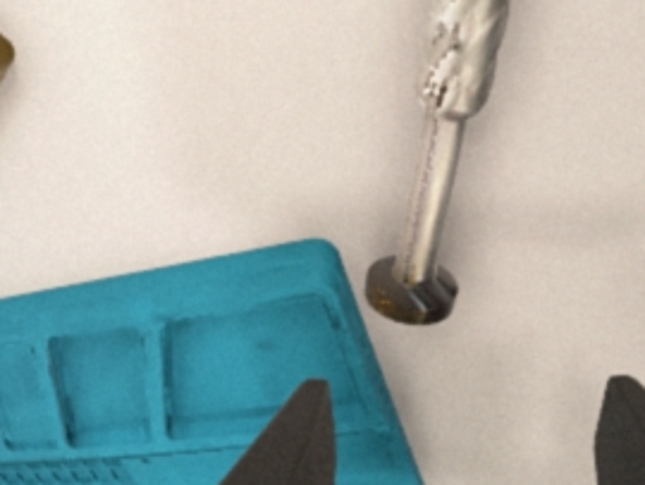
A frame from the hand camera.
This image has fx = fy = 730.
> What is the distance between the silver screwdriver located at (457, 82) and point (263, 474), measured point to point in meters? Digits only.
0.076
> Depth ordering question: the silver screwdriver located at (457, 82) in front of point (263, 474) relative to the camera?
no
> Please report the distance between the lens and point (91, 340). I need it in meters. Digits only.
0.182
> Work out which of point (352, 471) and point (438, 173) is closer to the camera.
point (438, 173)
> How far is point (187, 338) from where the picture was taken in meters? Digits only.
0.176
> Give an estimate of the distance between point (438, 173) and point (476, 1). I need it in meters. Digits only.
0.033
